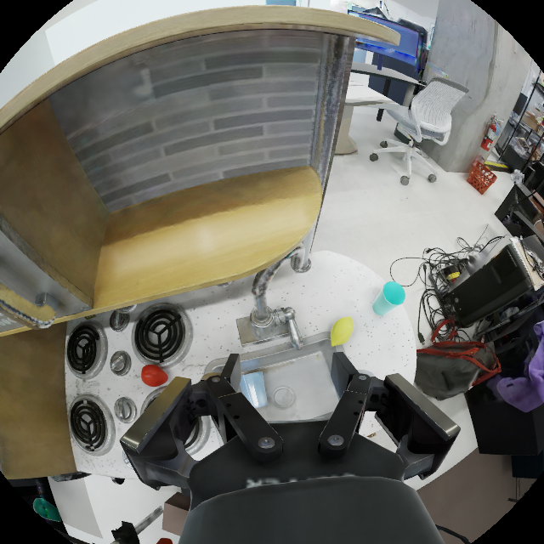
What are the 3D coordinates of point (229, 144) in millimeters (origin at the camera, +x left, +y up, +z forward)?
(45, 137, 220)

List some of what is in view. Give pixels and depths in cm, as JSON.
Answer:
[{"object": "white chair", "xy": [424, 120], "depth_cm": 114.0}, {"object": "teal cup", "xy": [382, 308], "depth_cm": 39.3}, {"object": "bag", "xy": [440, 370], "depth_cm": 64.3}, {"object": "tap lever", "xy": [288, 313], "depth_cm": 37.3}, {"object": "yellow lemon", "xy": [342, 328], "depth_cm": 37.5}, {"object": "red toy tomato", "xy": [152, 374], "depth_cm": 33.1}]

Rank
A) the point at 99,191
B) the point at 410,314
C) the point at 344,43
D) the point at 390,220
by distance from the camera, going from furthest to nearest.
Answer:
1. the point at 390,220
2. the point at 410,314
3. the point at 99,191
4. the point at 344,43

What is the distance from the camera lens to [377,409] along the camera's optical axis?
0.358 ft

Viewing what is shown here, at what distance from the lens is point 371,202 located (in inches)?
55.37

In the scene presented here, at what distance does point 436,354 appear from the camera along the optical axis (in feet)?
2.459

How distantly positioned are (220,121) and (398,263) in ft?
4.020

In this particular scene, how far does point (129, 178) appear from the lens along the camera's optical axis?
0.211 m

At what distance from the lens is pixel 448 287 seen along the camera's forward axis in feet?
3.469

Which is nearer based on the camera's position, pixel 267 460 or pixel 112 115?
pixel 267 460

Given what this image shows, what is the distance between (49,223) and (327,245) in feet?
3.940

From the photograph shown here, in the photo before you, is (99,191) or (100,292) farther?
(99,191)

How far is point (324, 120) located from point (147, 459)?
29.3 centimetres

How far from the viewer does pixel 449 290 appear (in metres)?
1.065

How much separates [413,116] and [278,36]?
64.70 inches

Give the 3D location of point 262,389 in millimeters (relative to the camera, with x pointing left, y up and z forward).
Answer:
(18, -214, 384)

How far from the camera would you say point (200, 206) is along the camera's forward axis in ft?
0.763

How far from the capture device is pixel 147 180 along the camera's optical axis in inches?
8.80
